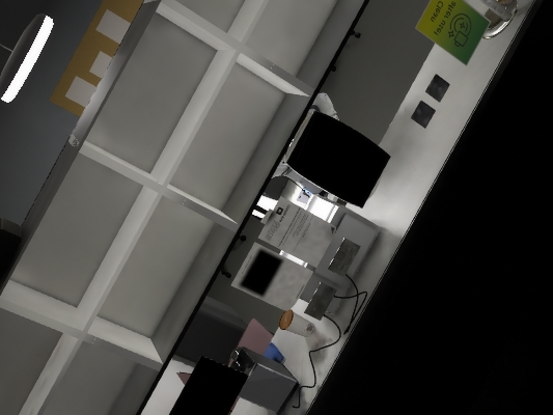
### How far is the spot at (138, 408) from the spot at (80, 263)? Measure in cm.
My estimate is 61 centimetres.

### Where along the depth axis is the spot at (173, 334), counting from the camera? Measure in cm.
The depth is 285 centimetres.

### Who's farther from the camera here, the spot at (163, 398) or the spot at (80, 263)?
It's the spot at (163, 398).

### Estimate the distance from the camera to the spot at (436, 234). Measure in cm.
Approximately 313 centimetres.

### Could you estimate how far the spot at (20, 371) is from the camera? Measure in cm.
Maybe 290 centimetres.

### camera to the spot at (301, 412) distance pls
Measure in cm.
The camera is 312 centimetres from the spot at (301, 412).

